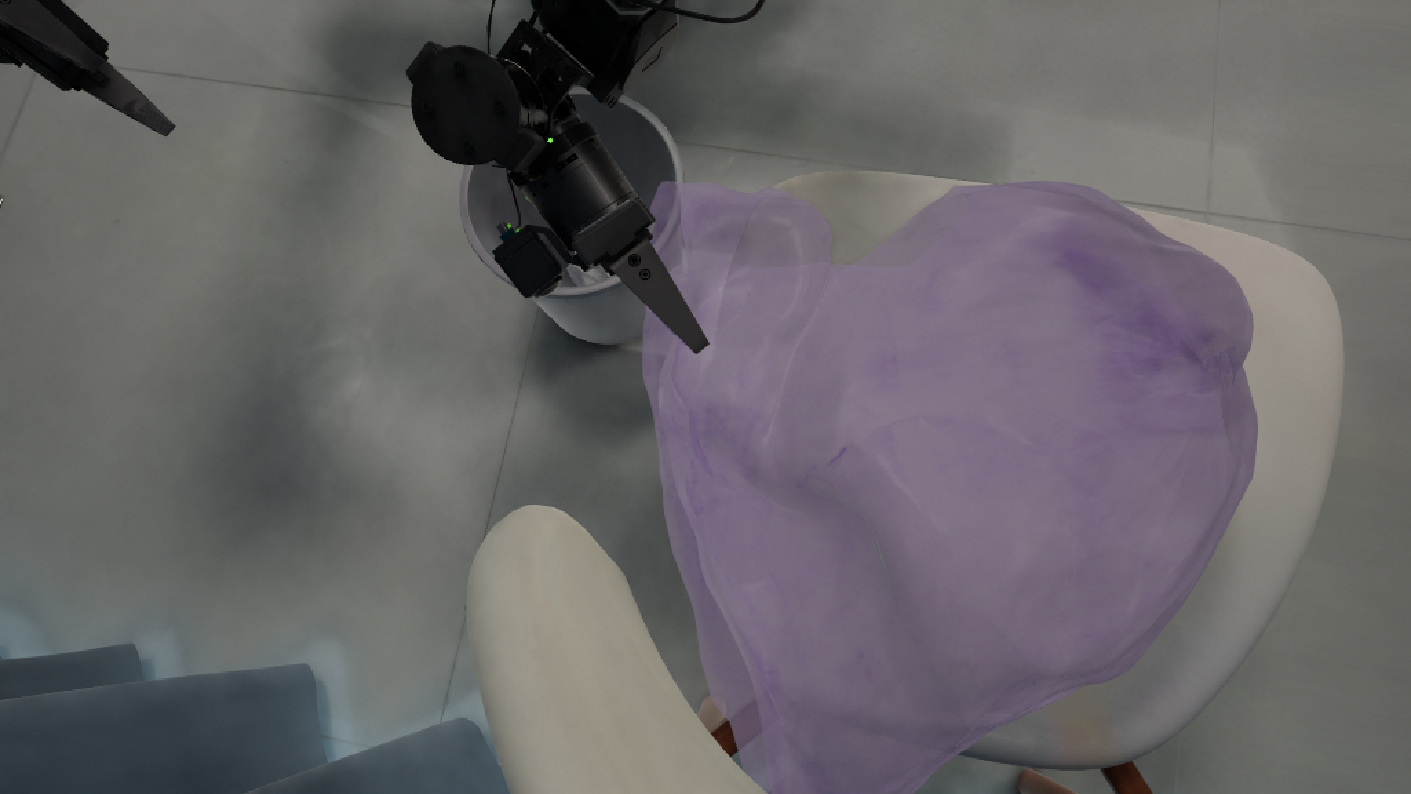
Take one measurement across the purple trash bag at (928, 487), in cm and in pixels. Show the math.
Actual size ≈ 33.1 cm
Endpoints: (663, 487), (1248, 487)
Size in the image = 1248 - 663 = 585 px
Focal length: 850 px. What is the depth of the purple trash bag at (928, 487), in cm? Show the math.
Distance from the camera = focal length × actual size / size in the image = 850 × 33.1 / 585 = 48.1 cm
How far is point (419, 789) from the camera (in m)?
0.733
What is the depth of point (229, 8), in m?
1.212
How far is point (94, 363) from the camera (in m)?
1.097
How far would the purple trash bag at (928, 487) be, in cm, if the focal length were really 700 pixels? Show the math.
Distance from the camera = focal length × actual size / size in the image = 700 × 33.1 / 585 = 39.6 cm
